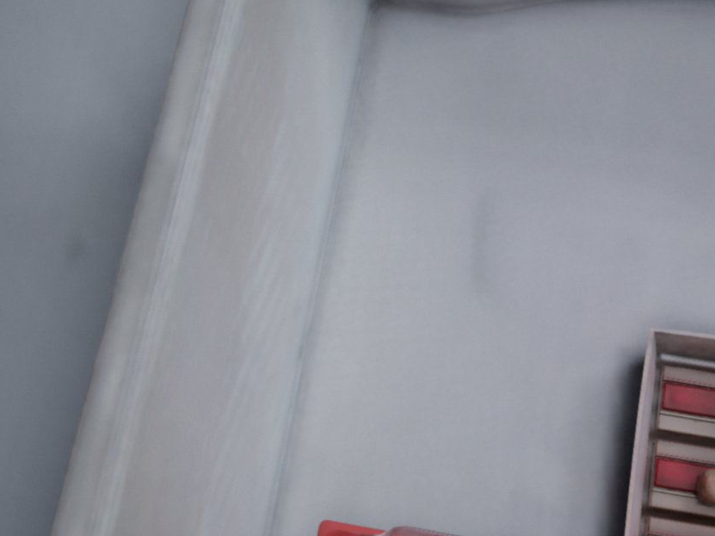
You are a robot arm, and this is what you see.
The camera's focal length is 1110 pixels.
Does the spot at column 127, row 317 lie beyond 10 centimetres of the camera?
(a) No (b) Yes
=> b
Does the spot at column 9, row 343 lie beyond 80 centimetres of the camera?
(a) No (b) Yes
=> a
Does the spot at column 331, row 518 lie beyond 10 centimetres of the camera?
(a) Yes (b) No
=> a
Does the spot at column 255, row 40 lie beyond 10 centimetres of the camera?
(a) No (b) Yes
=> b
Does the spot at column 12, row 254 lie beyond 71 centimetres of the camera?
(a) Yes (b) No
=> b
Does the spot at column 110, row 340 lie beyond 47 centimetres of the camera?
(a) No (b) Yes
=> a
